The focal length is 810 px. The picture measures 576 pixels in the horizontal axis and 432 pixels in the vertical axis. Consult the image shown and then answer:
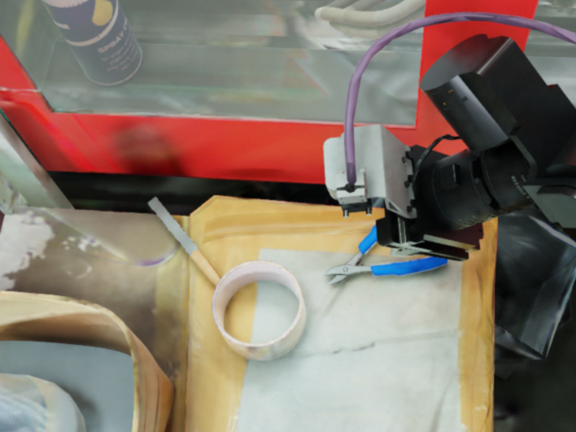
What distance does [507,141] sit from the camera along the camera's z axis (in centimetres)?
55.8

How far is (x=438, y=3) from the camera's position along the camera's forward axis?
1.963 ft

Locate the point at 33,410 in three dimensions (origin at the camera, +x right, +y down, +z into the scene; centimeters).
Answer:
(-20.3, 15.5, 65.0)

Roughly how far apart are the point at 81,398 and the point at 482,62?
1.467 feet

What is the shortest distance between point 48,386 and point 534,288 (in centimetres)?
101.5

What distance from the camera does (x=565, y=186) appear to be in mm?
502

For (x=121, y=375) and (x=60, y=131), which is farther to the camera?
(x=60, y=131)

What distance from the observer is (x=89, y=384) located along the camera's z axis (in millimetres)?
721

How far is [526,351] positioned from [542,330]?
0.069 metres

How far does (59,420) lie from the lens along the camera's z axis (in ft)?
2.130

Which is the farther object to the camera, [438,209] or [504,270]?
[504,270]

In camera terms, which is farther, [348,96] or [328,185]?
[328,185]

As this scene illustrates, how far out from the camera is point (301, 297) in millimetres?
768

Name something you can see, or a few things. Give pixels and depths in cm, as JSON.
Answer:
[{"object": "tape roll", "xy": [229, 288], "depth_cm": 80.9}, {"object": "silver file", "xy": [208, 271], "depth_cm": 82.6}, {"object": "blue handled pliers", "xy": [394, 269], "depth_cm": 81.2}]

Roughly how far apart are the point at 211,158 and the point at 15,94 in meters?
0.203

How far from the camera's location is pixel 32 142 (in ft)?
2.854

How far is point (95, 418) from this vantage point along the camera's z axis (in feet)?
2.322

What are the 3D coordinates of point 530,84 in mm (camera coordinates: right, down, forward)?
(158, -86, 529)
